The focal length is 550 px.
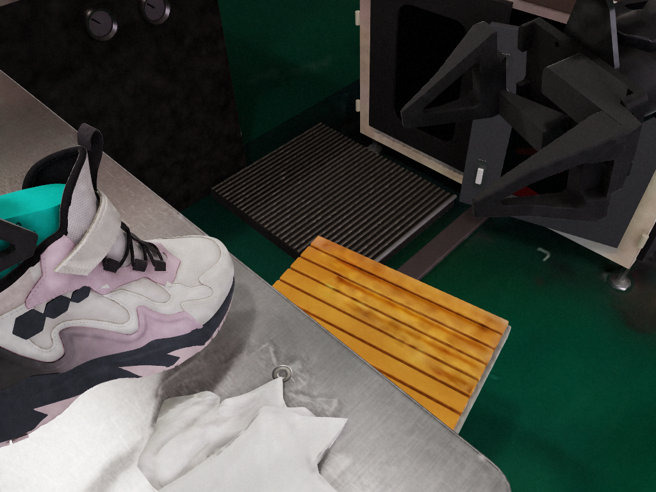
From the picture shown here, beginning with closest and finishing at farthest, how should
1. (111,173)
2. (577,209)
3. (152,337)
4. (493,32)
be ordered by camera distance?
(577,209) → (493,32) → (152,337) → (111,173)

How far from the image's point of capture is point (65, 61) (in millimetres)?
1303

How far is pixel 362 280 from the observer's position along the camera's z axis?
932 millimetres

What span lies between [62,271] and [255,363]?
8.78 inches

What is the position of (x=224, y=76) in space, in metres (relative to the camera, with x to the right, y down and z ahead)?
(-0.315, -0.516, 1.666)

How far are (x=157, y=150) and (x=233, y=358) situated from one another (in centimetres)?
124.3

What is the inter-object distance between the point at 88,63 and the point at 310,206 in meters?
0.743

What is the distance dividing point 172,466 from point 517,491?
988mm

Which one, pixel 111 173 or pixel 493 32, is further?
pixel 111 173

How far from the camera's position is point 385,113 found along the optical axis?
1.778m

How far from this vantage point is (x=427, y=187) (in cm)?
180.1

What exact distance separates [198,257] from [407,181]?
1416mm

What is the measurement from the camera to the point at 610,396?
132.3 centimetres

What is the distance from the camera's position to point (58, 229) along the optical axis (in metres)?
0.340

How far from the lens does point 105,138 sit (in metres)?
1.482

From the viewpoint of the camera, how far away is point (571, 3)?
1.192m

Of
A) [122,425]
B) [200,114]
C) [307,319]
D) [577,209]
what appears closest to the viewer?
[577,209]

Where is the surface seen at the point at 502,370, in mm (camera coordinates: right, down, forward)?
(440, 314, 1380)

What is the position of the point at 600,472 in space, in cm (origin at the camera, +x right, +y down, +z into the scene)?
(59.8, 49.7, 120.1)

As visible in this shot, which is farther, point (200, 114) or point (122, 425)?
point (200, 114)

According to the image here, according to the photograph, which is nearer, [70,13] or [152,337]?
[152,337]

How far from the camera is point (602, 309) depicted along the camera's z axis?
59.04 inches

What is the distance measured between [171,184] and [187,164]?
0.079 m
